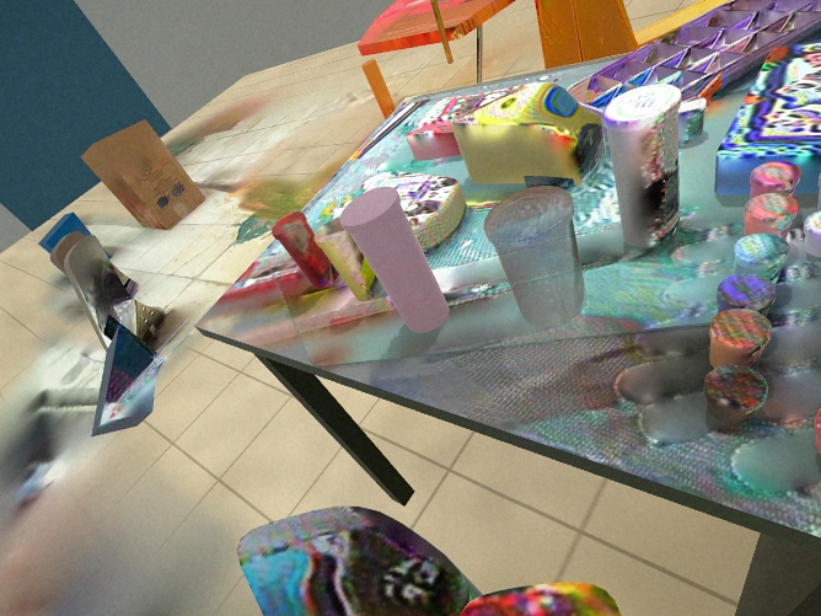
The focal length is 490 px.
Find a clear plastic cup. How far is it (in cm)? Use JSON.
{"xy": [540, 253], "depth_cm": 35.6}
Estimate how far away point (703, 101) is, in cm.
48.7
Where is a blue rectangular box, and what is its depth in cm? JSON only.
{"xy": [795, 106], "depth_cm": 41.9}
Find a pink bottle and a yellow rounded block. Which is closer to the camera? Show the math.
Pink bottle: pixel (388, 246), depth ≈ 40.2 cm
Yellow rounded block: pixel (506, 148), depth ≈ 55.4 cm
Compare the depths: 40.2 < 55.4
Answer: pink bottle
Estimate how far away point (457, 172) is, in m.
0.667
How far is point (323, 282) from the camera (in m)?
0.600
